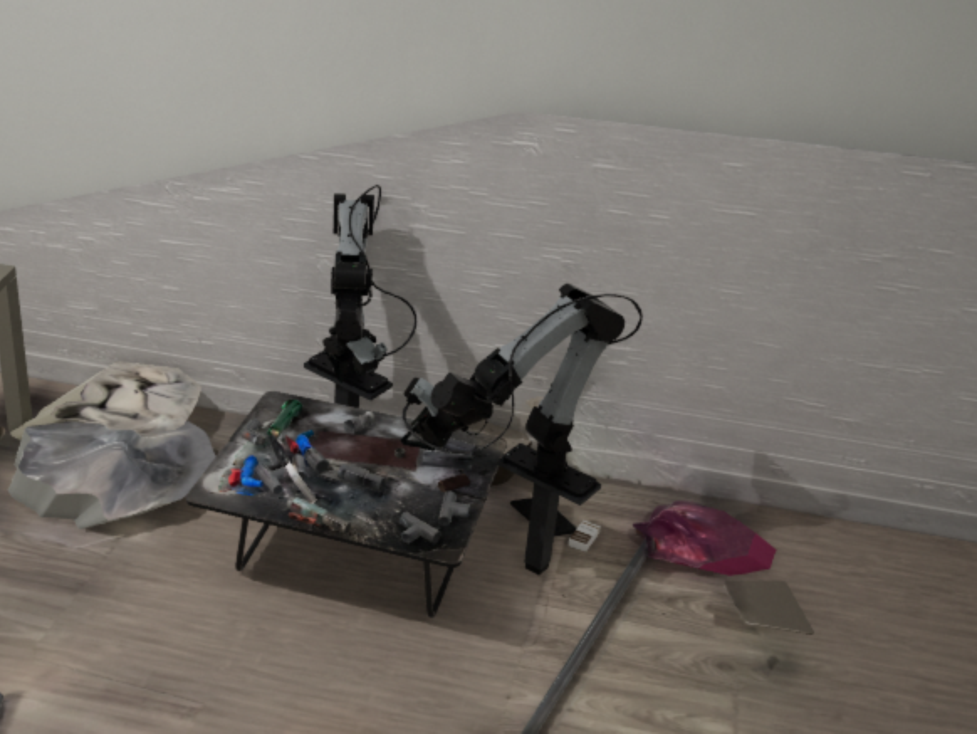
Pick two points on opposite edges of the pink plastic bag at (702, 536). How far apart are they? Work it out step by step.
Real size ≈ 31.3 cm
Opposite edges: (639, 522), (775, 553)
Size in the image = √((775 - 639)² + (553 - 522)²) = 139 px
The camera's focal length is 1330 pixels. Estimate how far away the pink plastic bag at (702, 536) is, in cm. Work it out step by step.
Depth = focal length · real size / size in the image = 1330 · 31.3 / 139 = 299.5 cm
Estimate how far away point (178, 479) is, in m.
3.121
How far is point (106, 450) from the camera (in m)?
3.074
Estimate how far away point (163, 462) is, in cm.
317.3
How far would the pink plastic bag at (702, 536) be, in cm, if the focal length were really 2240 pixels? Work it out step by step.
Depth = focal length · real size / size in the image = 2240 · 31.3 / 139 = 504.4 cm
